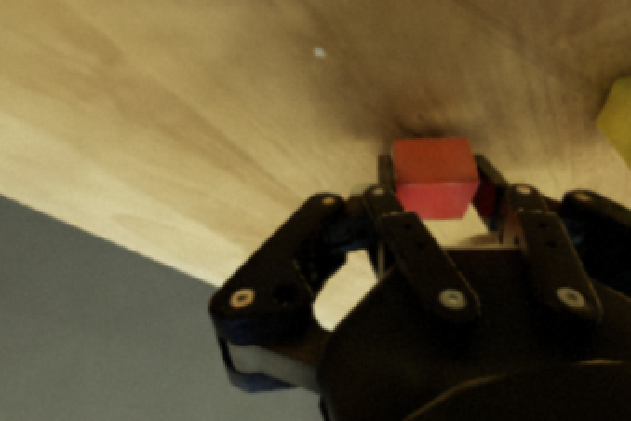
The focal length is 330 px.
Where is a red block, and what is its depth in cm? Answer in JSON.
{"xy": [438, 177], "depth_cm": 14.6}
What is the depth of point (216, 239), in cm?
24.6
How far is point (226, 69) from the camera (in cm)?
14.1
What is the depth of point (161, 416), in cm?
49.1
